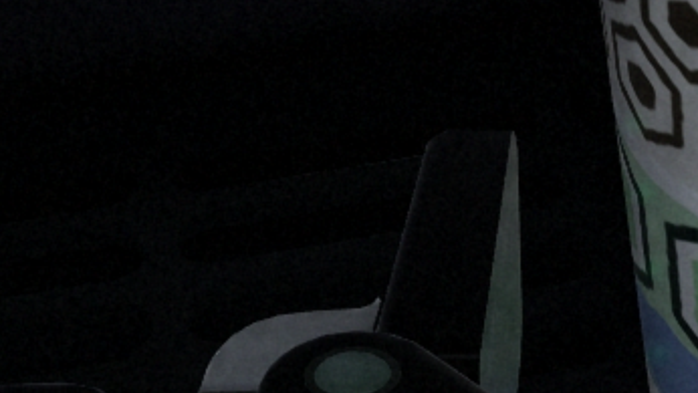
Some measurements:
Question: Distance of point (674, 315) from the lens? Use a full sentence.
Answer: In this image, the depth of point (674, 315) is roughly 235 mm.

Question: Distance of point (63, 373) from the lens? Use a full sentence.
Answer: In this image, the depth of point (63, 373) is roughly 280 mm.

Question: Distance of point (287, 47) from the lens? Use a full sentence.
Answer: In this image, the depth of point (287, 47) is roughly 333 mm.

